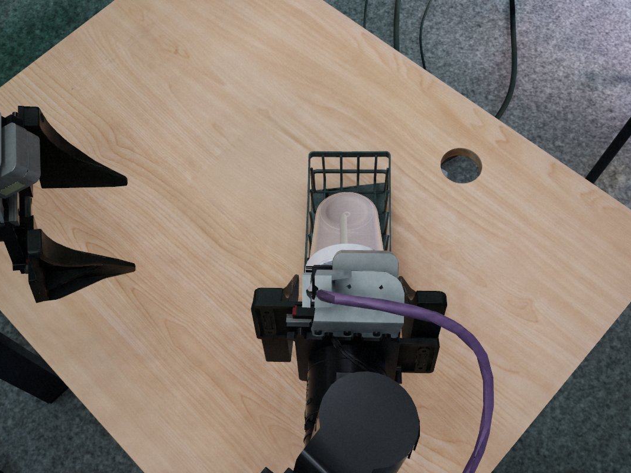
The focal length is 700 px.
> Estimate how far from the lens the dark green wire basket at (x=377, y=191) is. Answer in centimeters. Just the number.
80.6
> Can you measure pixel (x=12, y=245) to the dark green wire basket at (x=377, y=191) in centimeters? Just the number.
40.5
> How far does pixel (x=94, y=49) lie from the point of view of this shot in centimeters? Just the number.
97.6
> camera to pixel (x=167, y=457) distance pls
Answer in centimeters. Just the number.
73.6
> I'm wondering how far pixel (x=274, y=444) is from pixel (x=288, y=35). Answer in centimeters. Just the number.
55.3
